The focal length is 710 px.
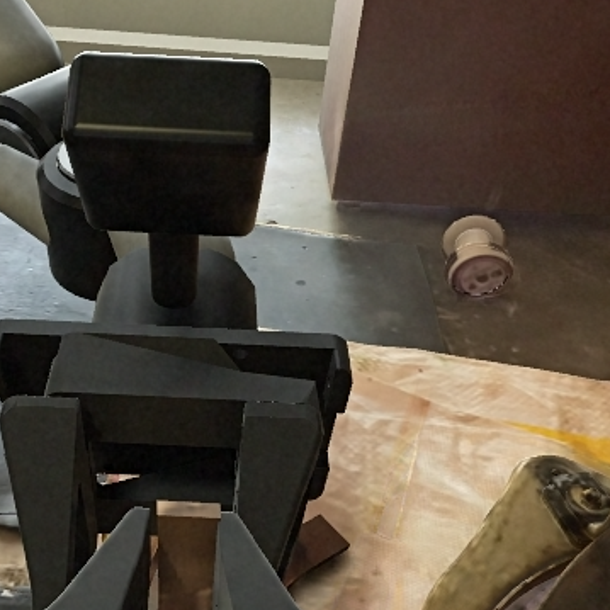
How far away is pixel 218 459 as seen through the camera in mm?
222

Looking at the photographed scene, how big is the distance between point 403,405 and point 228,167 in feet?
0.92

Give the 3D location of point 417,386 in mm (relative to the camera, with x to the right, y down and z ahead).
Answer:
(61, 46, 416)

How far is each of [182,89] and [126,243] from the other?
10.4cm

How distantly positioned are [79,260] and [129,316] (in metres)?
0.07

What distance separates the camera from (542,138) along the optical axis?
1203 millimetres

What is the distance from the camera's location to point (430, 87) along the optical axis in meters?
1.14

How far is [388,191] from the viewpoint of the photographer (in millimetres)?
1238

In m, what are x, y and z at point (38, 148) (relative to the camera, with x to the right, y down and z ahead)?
(-0.111, -0.065, 0.286)

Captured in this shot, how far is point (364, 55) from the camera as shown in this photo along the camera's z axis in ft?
3.61

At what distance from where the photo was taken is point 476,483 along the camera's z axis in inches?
14.40

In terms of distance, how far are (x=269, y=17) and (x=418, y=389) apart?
1.49m

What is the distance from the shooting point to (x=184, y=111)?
14.1 cm

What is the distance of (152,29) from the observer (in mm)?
1716
